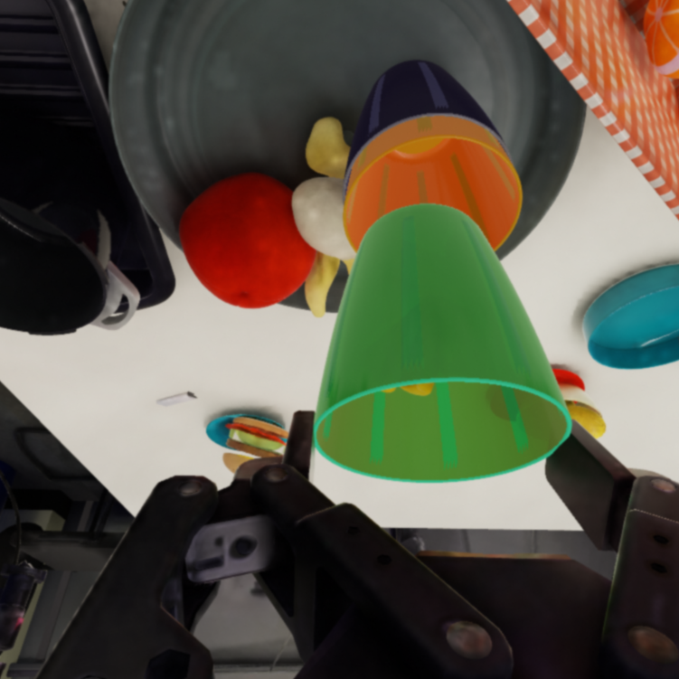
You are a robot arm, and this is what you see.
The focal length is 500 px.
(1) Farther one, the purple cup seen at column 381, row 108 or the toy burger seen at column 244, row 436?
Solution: toy burger
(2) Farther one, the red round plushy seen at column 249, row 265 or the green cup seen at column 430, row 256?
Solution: red round plushy
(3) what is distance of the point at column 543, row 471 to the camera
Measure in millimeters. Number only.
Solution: 706
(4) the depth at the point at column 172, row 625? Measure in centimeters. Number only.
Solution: 7.4
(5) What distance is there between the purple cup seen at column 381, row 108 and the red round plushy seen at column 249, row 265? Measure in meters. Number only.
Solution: 0.110
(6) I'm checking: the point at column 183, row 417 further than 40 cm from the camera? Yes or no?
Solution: Yes.
